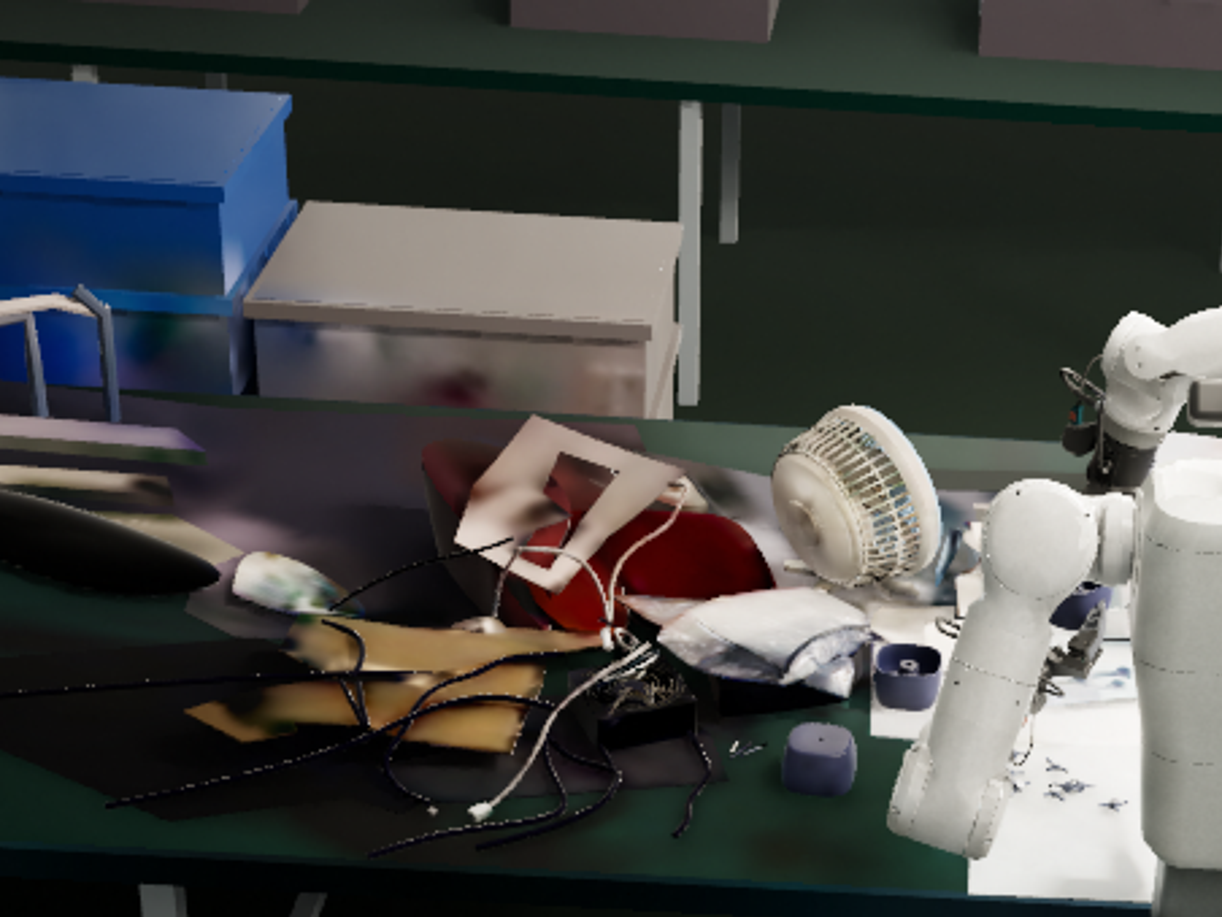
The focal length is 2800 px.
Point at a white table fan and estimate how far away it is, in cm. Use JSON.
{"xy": [804, 488], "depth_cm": 369.8}
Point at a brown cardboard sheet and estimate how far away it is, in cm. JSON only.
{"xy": [320, 704], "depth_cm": 335.1}
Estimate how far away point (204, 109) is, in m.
4.40
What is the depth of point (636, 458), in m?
3.75
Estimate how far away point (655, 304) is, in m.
4.28
